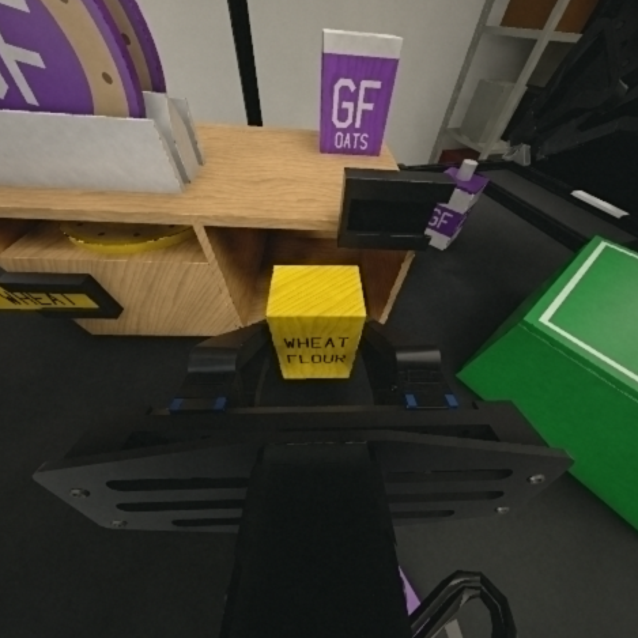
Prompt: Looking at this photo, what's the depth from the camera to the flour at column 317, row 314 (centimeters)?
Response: 11.5 centimeters.

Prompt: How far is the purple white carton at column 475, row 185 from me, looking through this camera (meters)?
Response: 0.275 meters.

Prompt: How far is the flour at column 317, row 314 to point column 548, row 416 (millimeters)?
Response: 188 millimeters.

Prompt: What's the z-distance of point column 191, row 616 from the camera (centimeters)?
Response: 12.7 centimeters.

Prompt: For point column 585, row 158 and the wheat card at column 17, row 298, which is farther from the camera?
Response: Point column 585, row 158.

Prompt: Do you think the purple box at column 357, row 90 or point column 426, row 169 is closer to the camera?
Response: The purple box at column 357, row 90.

